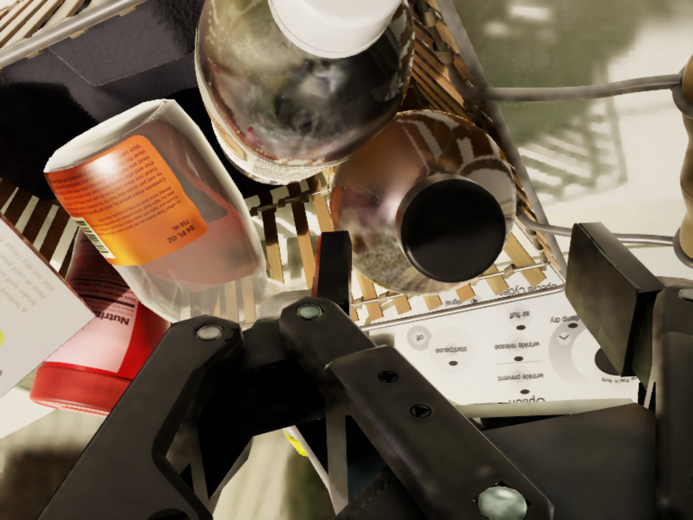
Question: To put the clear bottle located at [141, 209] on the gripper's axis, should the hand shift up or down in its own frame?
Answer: Down.

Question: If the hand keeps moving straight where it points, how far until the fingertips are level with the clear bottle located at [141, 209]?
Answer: 0.130 m.

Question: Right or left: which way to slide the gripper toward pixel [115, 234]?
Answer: Left.

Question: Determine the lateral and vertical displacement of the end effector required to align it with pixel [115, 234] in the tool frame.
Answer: Left 0.136 m; down 0.053 m.

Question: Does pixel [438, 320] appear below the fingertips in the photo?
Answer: Yes.

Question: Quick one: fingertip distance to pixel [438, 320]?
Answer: 0.317 m.

